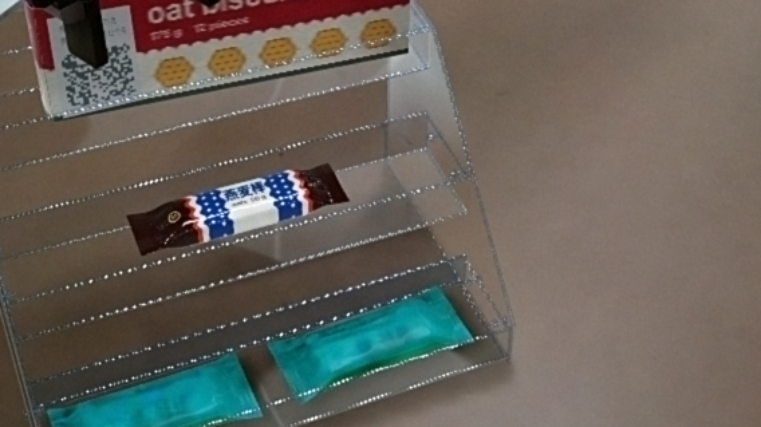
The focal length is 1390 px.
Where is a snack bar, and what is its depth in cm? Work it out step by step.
Pixel: (150, 225)
Edges: (134, 236), (338, 180)
Apparent size = sqrt((338 - 134)**2 + (236 - 180)**2) = 212 px
True size ~ 13.9 cm
Depth = focal length * true size / apparent size = 1390 * 13.9 / 212 = 91.1 cm
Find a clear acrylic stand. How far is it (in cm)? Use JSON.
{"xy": [393, 167], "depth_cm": 96.1}
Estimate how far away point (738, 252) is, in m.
1.021
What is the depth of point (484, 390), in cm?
91.4
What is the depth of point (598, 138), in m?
1.109
